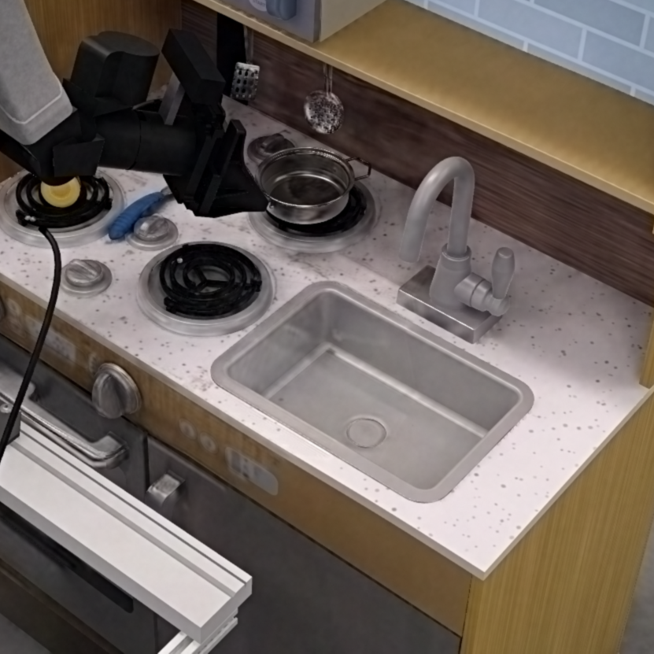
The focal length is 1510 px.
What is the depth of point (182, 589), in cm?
113.0
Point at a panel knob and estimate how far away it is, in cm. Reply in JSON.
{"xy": [112, 384], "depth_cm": 144.9}
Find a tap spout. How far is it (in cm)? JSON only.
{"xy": [457, 225], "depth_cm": 141.2}
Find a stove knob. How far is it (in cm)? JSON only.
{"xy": [86, 278], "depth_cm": 148.1}
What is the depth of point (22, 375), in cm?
157.3
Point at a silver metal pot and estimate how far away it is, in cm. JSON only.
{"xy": [330, 179], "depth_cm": 156.5}
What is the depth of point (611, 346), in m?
1.458
